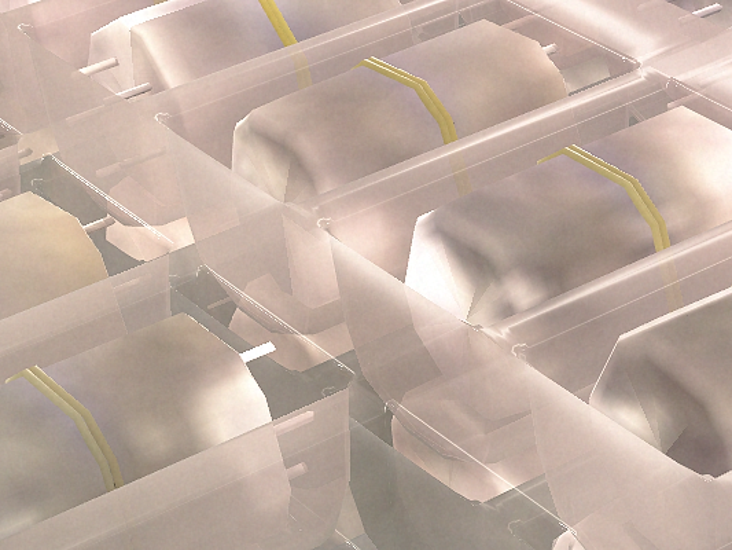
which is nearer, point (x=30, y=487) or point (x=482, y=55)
point (x=30, y=487)
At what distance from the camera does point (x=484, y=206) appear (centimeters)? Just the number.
42.8
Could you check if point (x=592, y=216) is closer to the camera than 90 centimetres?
Yes
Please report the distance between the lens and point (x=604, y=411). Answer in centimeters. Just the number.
40.2
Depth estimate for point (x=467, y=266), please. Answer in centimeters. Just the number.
42.6
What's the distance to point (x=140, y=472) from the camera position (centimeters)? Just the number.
38.3
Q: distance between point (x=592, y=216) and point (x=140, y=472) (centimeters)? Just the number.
9.1
